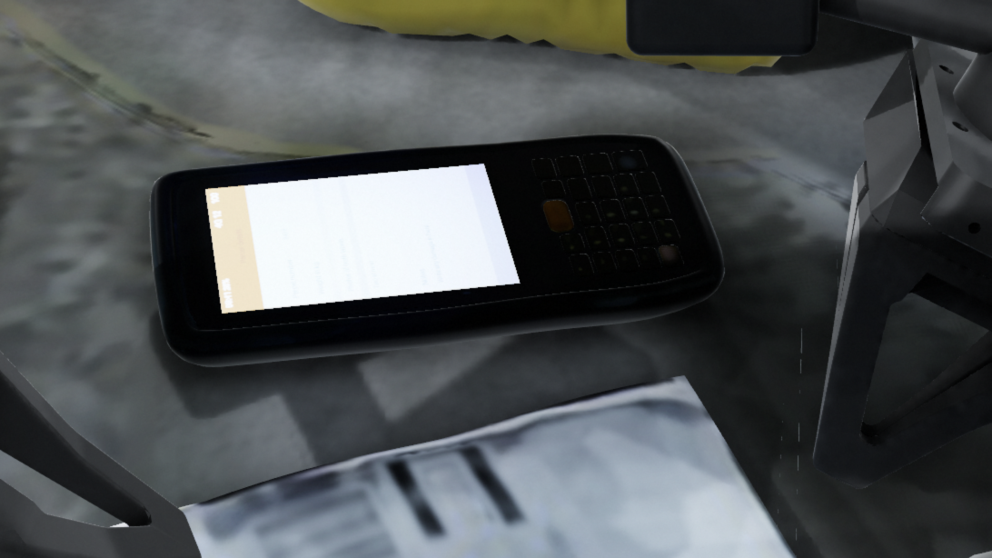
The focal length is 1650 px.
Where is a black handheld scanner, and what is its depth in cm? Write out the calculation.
Location: (411, 244)
Endpoints: (153, 273), (709, 218)
Size in the image = sqrt((709 - 153)**2 + (273 - 218)**2) = 559 px
Actual size ~ 16.7 cm
Depth = focal length * actual size / size in the image = 1650 * 16.7 / 559 = 49.3 cm
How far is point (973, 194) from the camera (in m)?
0.337
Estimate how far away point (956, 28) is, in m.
0.366
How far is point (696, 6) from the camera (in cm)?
36.1
